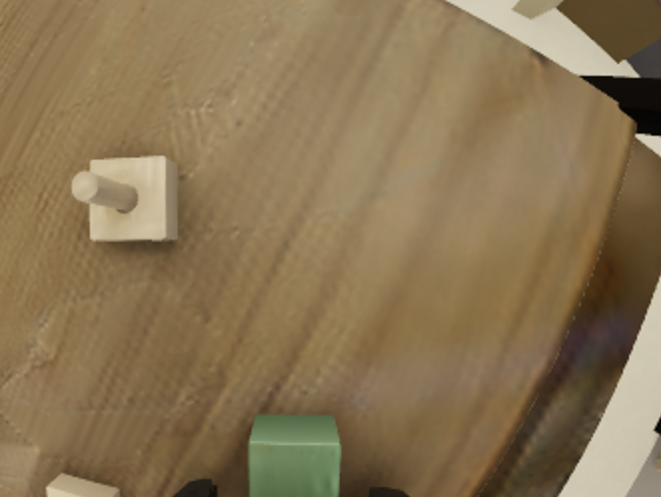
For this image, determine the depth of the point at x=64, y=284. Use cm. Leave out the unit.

16.4

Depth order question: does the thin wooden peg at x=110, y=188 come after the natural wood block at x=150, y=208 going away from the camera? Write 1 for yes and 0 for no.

0

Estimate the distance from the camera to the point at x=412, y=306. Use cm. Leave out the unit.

17.5

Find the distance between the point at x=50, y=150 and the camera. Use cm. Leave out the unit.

16.2

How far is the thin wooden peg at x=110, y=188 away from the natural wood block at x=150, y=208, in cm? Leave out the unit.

2.4

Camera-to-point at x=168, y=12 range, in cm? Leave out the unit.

16.5

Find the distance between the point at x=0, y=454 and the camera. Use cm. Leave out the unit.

16.1

